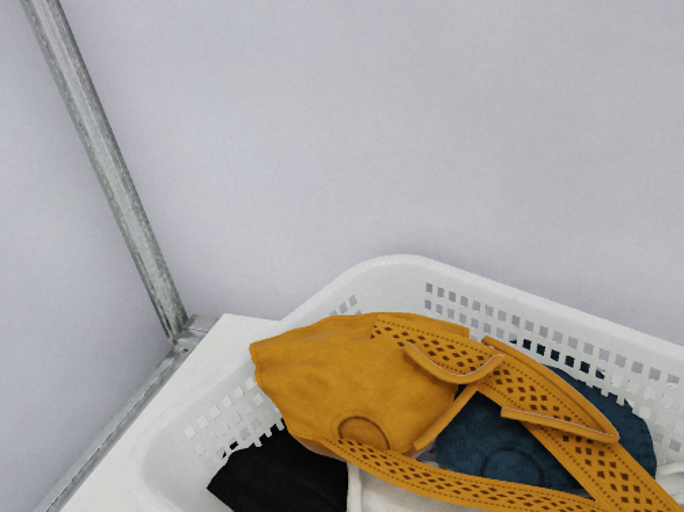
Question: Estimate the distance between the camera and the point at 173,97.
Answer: The depth is 21.7 in.

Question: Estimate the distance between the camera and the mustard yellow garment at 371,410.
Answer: The depth is 15.5 in.

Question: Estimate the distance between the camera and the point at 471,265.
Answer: The depth is 20.8 in.

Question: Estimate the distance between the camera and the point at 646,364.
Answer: The depth is 16.1 in.

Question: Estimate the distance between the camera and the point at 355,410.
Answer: The depth is 15.6 in.

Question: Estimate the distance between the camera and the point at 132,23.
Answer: The depth is 20.7 in.

